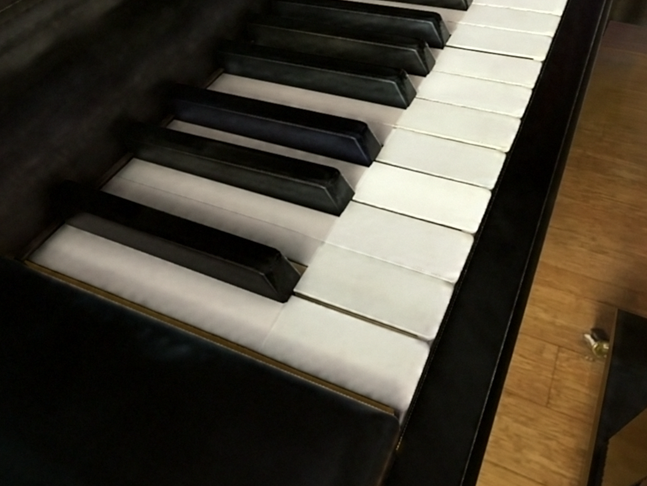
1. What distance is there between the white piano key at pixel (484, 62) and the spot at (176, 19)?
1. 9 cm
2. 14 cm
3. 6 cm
2. 14 cm
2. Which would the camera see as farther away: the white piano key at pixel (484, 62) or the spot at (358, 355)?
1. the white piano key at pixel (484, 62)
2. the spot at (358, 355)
1. the white piano key at pixel (484, 62)
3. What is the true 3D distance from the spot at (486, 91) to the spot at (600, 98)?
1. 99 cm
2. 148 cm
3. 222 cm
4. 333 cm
2. 148 cm
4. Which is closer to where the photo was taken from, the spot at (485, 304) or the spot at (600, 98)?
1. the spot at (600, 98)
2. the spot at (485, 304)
2. the spot at (485, 304)
